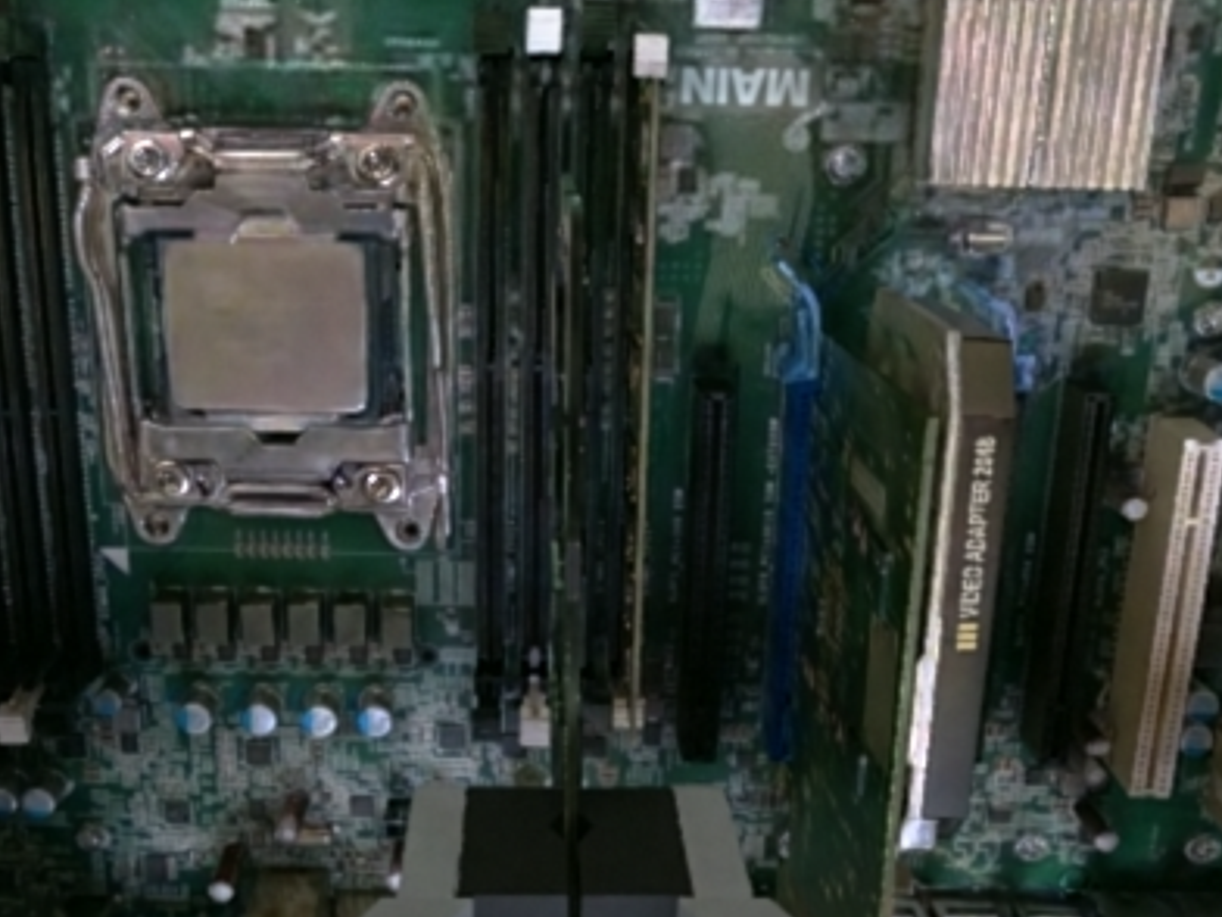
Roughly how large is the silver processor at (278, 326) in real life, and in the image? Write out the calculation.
Real size ~ 5.4 cm
Opposite edges: (149, 330), (401, 324)
Apparent size = sqrt((401 - 149)**2 + (330 - 324)**2) = 252 px
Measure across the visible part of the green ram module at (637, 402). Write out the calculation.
Real size ~ 13.2 cm
Opposite edges: (627, 723), (648, 75)
Apparent size = sqrt((648 - 627)**2 + (723 - 75)**2) = 648 px
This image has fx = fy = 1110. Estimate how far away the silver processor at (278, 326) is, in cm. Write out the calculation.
Distance = focal length * real size / apparent size = 1110 * 5.4 / 252 = 23.8 cm
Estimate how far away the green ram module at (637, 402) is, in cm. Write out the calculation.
Distance = focal length * real size / apparent size = 1110 * 13.2 / 648 = 22.6 cm
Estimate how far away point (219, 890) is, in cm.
26.2
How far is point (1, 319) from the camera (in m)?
0.24
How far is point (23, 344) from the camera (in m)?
0.24
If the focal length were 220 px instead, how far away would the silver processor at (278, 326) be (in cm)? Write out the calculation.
Distance = focal length * real size / apparent size = 220 * 5.4 / 252 = 4.7 cm
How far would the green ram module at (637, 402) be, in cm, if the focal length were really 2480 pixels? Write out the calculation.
Distance = focal length * real size / apparent size = 2480 * 13.2 / 648 = 50.5 cm
